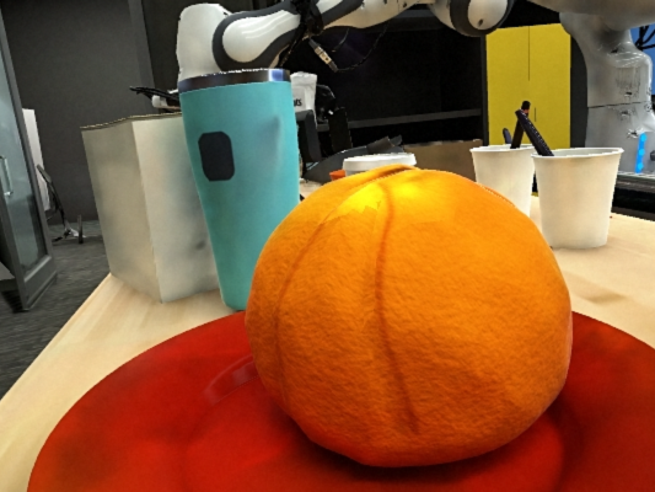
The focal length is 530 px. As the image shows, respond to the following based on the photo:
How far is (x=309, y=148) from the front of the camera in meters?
1.387

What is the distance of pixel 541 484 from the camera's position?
0.196 metres

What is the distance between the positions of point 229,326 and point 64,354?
0.434 ft

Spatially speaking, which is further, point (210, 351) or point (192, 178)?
point (192, 178)

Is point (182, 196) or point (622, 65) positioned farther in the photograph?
point (622, 65)

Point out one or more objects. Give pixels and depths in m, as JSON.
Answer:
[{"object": "white cup", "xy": [586, 210], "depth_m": 0.494}, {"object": "round orange fruit", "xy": [381, 269], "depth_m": 0.190}]

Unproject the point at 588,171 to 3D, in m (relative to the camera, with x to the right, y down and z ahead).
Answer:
(0.232, -0.066, 0.481)

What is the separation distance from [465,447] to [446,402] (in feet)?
0.069

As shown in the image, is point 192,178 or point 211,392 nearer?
point 211,392

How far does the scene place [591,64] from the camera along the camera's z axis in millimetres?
1057

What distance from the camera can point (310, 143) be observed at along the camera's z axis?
4.560ft

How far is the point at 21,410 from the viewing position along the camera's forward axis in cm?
29.1

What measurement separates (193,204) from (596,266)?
34.7 centimetres

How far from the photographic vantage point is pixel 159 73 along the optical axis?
1.757m

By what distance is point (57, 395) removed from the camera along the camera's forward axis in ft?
0.999

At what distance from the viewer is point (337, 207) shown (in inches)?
8.35

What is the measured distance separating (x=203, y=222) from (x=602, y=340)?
32.6 cm

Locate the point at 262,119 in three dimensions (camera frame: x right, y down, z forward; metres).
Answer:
(-0.046, -0.089, 0.376)
